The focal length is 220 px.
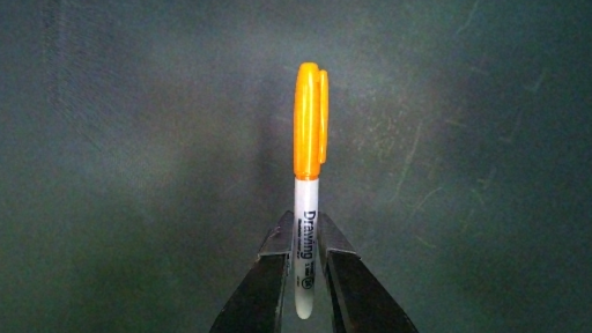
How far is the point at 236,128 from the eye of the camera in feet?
0.62

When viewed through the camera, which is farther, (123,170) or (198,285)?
(198,285)

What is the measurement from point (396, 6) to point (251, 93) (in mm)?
126

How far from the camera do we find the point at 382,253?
0.721 ft

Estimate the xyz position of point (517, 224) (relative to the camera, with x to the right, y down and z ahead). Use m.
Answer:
(0.207, 0.055, 0.211)

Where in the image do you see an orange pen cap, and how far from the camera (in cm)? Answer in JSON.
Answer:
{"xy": [312, 91], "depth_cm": 9.6}

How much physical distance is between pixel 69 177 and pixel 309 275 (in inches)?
9.07

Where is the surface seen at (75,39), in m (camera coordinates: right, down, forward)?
(-0.170, -0.097, 0.173)

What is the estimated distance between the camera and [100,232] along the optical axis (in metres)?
0.22

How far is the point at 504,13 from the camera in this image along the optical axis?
0.17m

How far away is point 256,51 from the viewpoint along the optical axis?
174 mm

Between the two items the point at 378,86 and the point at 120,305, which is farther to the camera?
the point at 120,305

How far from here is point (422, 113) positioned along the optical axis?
18.5 centimetres

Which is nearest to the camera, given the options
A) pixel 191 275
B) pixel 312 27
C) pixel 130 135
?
pixel 312 27

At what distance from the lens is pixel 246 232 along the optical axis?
215 mm

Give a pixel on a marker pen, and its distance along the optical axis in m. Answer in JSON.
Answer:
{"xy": [301, 251], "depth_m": 0.117}

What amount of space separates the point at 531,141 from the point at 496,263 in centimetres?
12.0

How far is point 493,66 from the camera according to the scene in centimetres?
17.6

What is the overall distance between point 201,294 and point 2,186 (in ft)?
0.68
